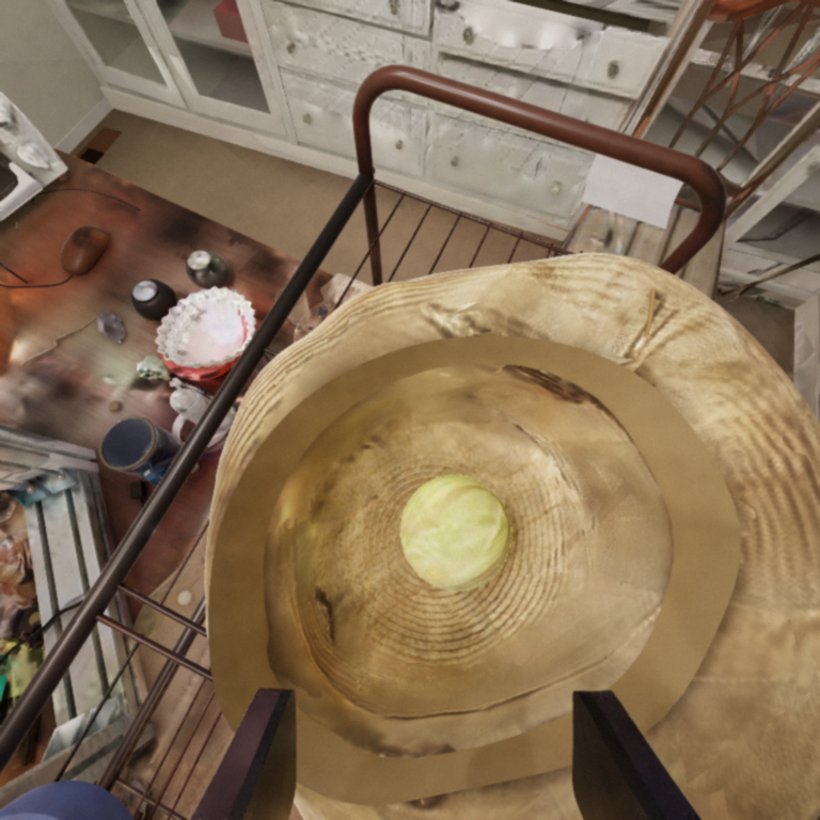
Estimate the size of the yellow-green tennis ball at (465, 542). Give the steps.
True span ≈ 6.0 cm
Opposite edges: (415, 492), (496, 573)
Span in the image = √((496 − 415)² + (573 − 492)²) = 115 px
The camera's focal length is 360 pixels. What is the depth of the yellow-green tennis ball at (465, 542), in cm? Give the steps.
Depth = focal length × true span / span in the image = 360 × 6.0 / 115 = 18.8 cm
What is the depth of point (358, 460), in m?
0.251
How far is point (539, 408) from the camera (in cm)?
22.0
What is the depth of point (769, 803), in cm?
11.5
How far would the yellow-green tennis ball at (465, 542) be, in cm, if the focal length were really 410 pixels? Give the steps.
Depth = focal length × true span / span in the image = 410 × 6.0 / 115 = 21.4 cm
